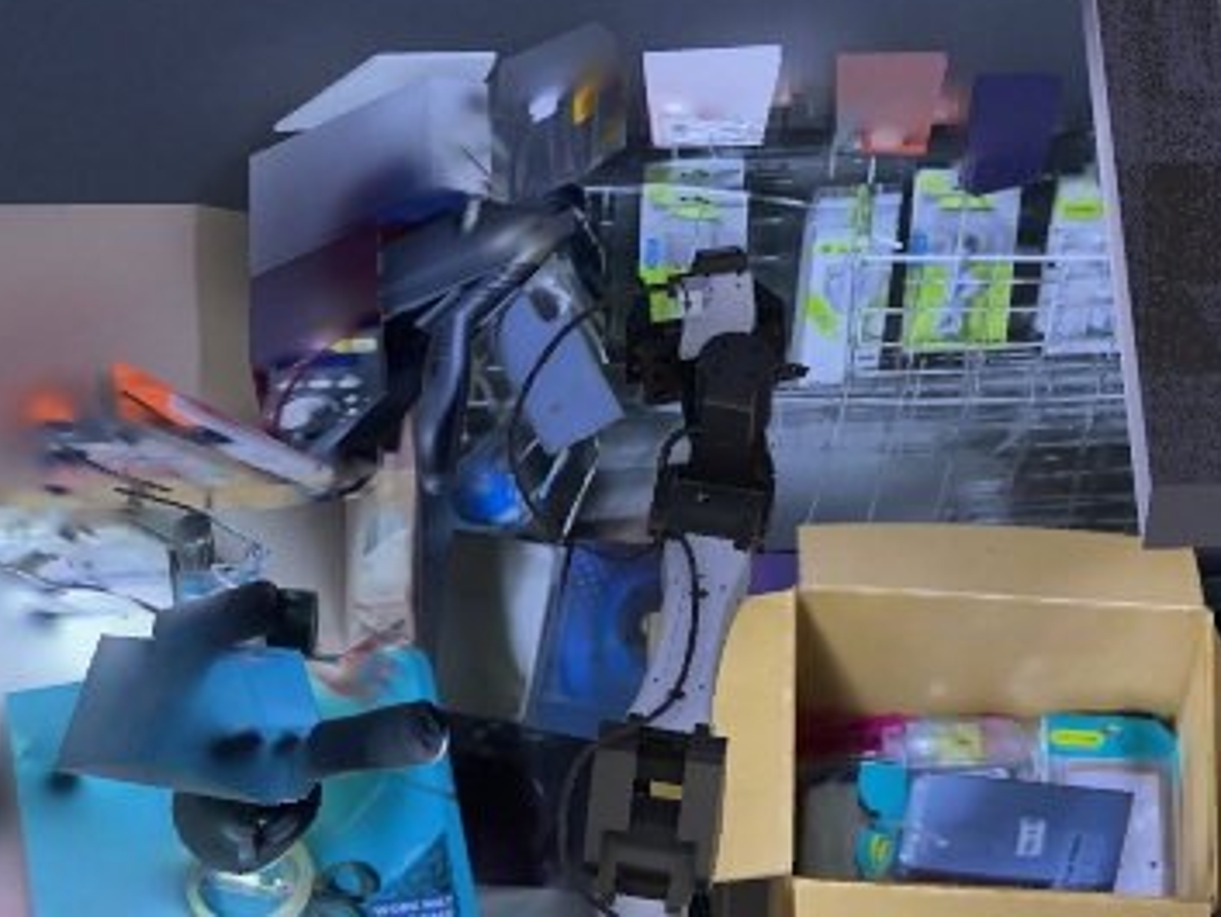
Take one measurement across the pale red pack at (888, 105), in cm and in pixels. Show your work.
True size ≈ 7.2 cm
Edges: (837, 105), (936, 105)
Size in pixels = 936 - 837 = 99 px
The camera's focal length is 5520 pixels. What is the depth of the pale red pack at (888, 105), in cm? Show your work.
Distance = focal length · true size / size in pixels = 5520 · 7.2 / 99 = 401.5 cm
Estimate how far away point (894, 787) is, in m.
4.157
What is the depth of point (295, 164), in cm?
396.8
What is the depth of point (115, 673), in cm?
390.5
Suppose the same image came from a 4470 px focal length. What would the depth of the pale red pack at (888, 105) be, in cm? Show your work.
Distance = focal length · true size / size in pixels = 4470 · 7.2 / 99 = 325.1 cm
